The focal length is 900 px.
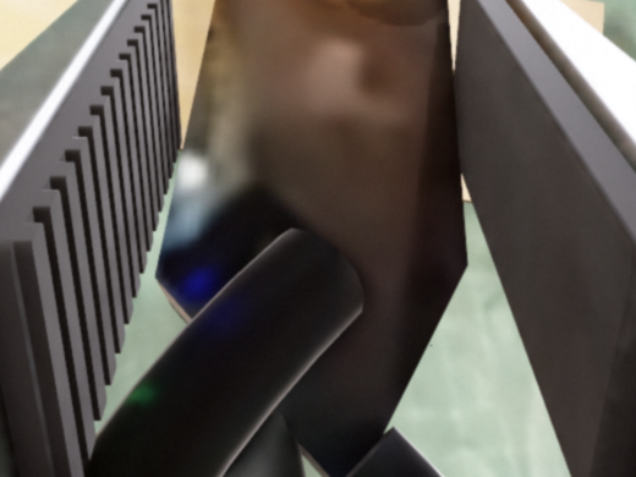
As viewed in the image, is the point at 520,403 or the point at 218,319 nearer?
the point at 218,319

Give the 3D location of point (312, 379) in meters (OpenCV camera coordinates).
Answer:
(-0.001, 0.015, 0.094)

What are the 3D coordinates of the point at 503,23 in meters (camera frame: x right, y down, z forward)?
(0.018, -0.021, 0.088)

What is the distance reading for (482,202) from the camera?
0.093 m

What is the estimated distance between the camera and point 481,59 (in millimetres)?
93

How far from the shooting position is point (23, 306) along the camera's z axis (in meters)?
0.052

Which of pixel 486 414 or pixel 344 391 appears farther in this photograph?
pixel 486 414

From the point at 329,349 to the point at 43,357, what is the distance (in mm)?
45

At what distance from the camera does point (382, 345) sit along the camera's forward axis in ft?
0.316

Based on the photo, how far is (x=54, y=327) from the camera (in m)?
0.055

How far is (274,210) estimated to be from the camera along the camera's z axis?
0.099 meters

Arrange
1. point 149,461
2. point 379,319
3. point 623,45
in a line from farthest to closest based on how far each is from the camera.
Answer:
point 623,45, point 379,319, point 149,461

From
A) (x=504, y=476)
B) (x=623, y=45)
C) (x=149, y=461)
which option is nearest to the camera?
(x=149, y=461)

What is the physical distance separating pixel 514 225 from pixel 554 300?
14mm

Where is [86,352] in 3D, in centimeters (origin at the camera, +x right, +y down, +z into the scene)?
(-1.6, 0.8, 6.4)

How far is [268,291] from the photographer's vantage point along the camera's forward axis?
8.5 cm

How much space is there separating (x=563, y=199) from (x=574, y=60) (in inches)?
0.68

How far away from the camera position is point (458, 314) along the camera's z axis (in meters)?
0.218

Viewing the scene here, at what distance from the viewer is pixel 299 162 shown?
0.334 ft

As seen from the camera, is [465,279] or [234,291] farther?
[465,279]

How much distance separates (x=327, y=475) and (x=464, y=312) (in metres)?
0.131
